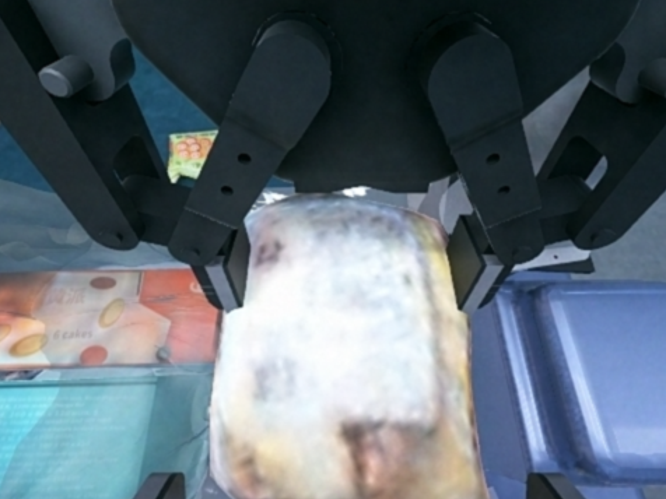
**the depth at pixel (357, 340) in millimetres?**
102 mm.

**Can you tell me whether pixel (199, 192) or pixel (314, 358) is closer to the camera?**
Pixel (199, 192).

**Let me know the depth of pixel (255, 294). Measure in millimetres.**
109 mm.

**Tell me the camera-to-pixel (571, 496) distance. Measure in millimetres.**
73 mm.

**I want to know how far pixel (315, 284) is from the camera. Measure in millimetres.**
109 mm.

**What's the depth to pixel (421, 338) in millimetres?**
104 mm.

